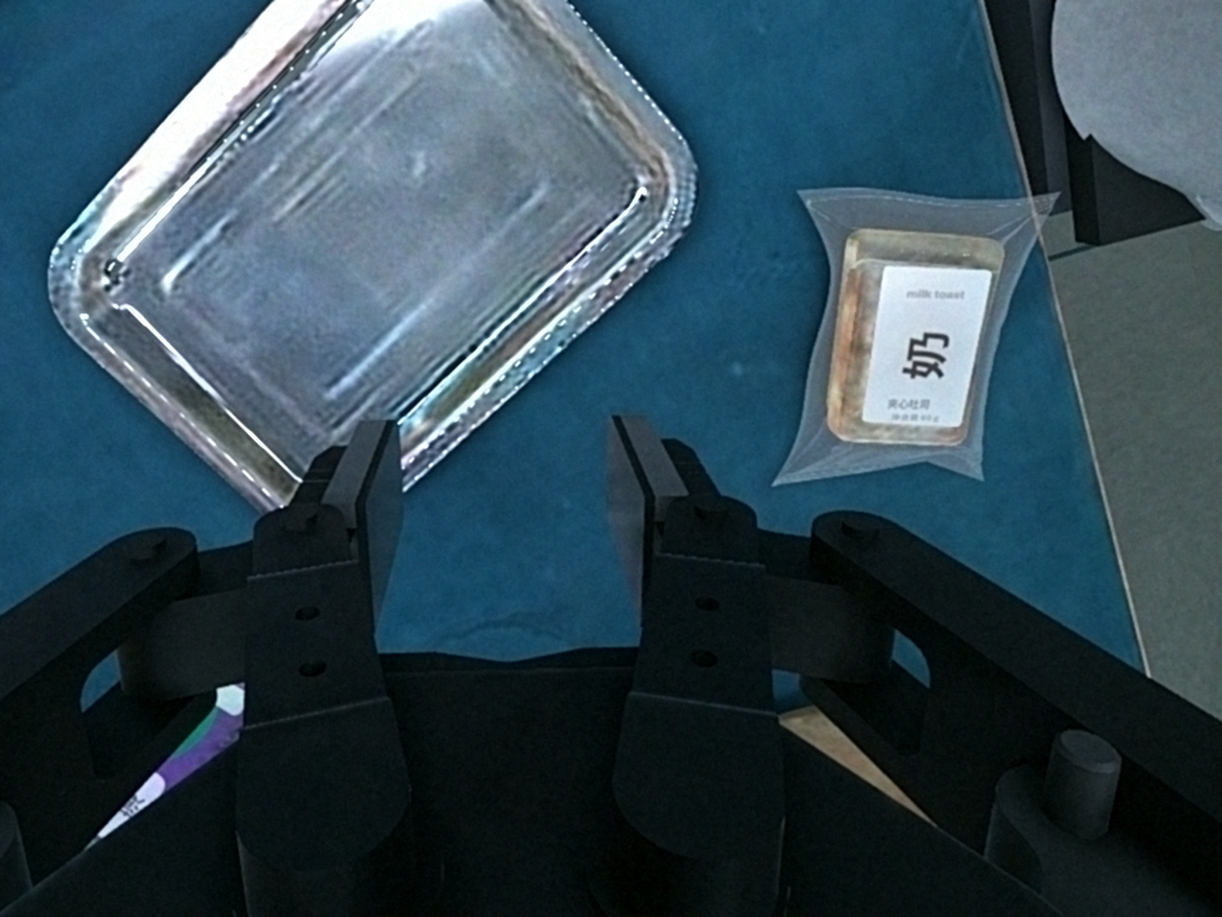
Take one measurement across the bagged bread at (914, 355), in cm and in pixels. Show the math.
Actual span ≈ 12.3 cm
Edges: (905, 464), (928, 196)
Apparent span = √((928 − 905)² + (464 − 196)²) = 269 px
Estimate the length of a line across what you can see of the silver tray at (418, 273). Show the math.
Actual span ≈ 26.2 cm
Edges: (166, 425), (580, 12)
Apparent span = √((580 − 166)² + (425 − 12)²) = 585 px
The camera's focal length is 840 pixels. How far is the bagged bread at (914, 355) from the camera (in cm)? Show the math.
Distance from the camera = focal length × actual span ÷ apparent span = 840 × 12.3 ÷ 269 = 38.4 cm
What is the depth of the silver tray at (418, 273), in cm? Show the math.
Distance from the camera = focal length × actual span ÷ apparent span = 840 × 26.2 ÷ 585 = 37.6 cm
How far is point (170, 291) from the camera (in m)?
0.392
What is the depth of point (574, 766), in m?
0.073
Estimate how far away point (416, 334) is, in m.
0.399
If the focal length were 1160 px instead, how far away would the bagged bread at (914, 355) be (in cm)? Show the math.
Distance from the camera = focal length × actual span ÷ apparent span = 1160 × 12.3 ÷ 269 = 53.0 cm
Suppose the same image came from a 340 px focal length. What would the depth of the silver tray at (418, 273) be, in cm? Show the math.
Distance from the camera = focal length × actual span ÷ apparent span = 340 × 26.2 ÷ 585 = 15.2 cm
